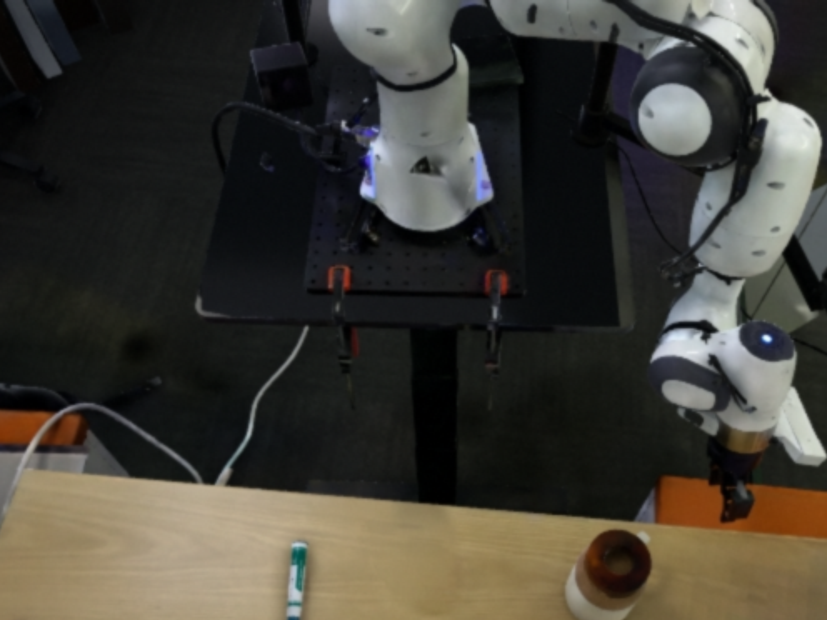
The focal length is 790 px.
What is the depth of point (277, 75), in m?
1.19
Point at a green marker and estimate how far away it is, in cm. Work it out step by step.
Pixel: (297, 547)
Edges: (292, 616), (300, 541)
Apparent size = √((300 - 292)² + (616 - 541)²) = 75 px
Physical size ≈ 9.4 cm
Distance from the camera = focal length · physical size / apparent size = 790 · 9.4 / 75 = 99.0 cm
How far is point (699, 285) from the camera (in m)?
1.05
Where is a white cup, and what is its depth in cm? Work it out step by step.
Pixel: (594, 604)
Edges: (570, 573), (628, 611)
Apparent size = √((628 - 570)² + (611 - 573)²) = 69 px
Physical size ≈ 8.3 cm
Distance from the camera = focal length · physical size / apparent size = 790 · 8.3 / 69 = 95.0 cm
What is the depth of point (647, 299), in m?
2.24
